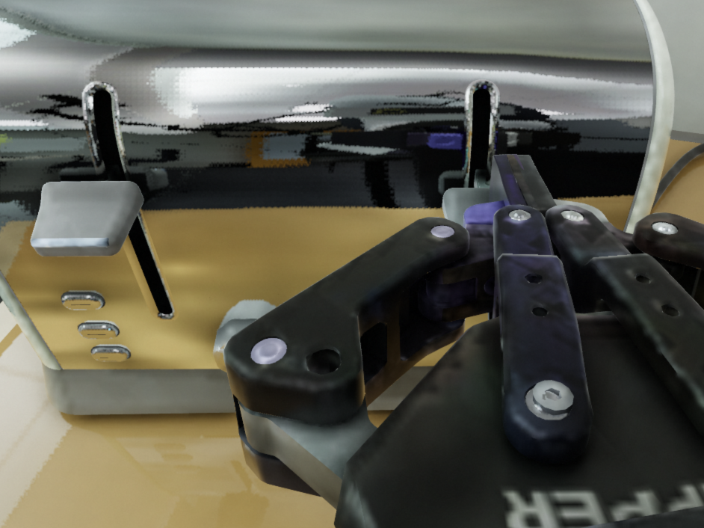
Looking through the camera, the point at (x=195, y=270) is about 20.9 centimeters away.
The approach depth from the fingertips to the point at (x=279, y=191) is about 1.3 centimeters.
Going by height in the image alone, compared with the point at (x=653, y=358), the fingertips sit higher.
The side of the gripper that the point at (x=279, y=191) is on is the left.
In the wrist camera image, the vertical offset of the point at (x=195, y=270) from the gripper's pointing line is 4.5 centimeters down.
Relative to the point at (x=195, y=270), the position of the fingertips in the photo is higher.
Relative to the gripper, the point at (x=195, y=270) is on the left.
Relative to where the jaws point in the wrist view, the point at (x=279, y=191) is 1.0 centimeters down.
